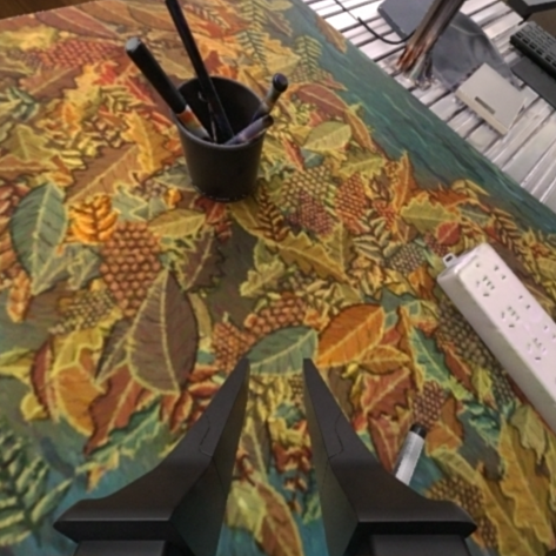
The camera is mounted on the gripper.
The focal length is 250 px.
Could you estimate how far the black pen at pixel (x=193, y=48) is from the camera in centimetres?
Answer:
21.0
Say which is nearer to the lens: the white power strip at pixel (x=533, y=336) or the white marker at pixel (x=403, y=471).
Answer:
white marker
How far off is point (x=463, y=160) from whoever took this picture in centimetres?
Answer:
38.6
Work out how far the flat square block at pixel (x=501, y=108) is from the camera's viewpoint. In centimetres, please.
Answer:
43.0
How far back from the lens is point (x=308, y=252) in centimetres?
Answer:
28.2
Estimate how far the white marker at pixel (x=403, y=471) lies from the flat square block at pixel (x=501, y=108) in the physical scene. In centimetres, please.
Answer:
59.0
